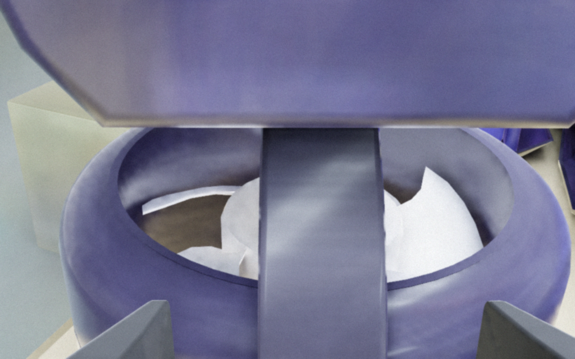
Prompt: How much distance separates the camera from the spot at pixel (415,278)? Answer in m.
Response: About 0.151m from the camera.

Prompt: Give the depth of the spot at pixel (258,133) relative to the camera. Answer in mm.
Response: Estimated at 260mm.

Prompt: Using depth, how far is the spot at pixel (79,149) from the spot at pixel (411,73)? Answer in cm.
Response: 132.5cm

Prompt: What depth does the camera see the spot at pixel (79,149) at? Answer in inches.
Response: 52.5in, roughly.

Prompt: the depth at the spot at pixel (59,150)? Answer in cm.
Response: Roughly 135.9cm.

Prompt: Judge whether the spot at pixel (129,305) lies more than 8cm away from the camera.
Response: yes

